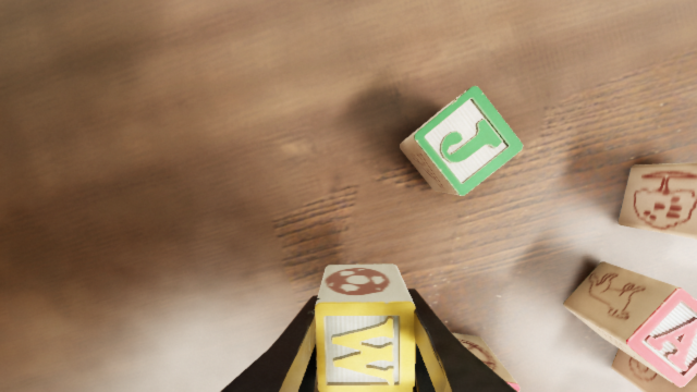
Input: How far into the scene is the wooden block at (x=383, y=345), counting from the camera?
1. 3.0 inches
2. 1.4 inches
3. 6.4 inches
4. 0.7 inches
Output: 1
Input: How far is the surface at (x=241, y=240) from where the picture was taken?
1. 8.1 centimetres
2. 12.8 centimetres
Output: 2
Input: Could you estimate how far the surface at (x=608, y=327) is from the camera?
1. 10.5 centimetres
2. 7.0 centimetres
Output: 1
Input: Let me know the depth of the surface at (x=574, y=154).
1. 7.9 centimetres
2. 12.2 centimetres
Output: 2
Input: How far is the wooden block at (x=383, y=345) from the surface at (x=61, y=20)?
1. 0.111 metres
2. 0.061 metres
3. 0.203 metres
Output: 3
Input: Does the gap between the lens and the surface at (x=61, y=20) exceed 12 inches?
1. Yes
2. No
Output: 2
